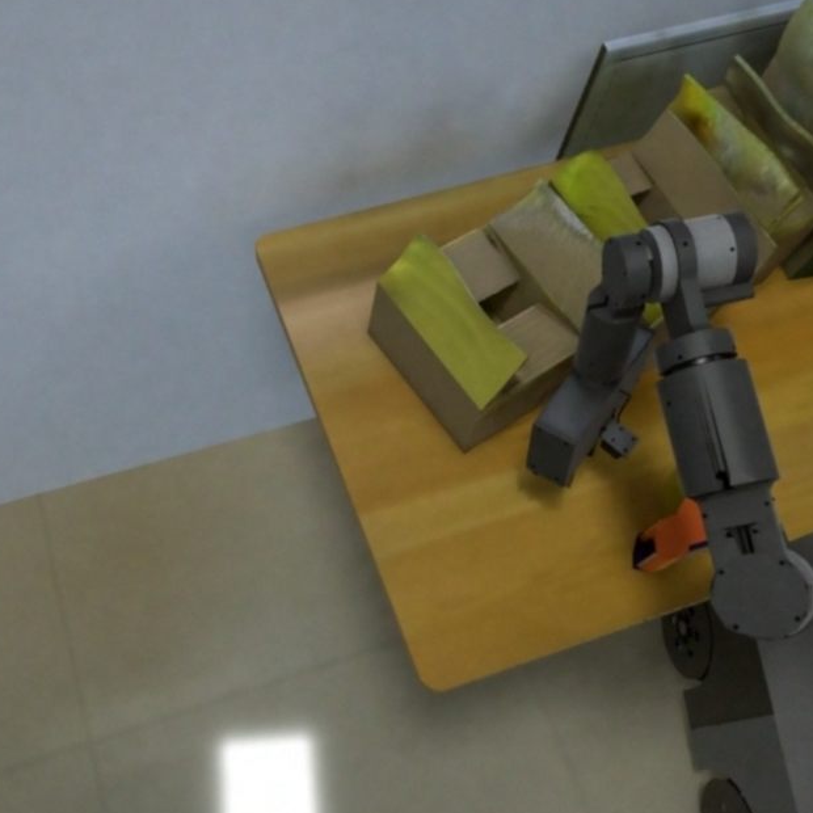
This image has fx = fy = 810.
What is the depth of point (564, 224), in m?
0.87
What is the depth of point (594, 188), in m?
0.87
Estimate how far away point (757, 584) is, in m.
0.59
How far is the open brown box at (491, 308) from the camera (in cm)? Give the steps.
Physical size ≈ 25.3 cm
Edges: (403, 379), (590, 231)
Apparent size = √((590 − 403)² + (379 − 231)²) = 238 px
Depth = focal length × physical size / apparent size = 810 × 25.3 / 238 = 86.1 cm
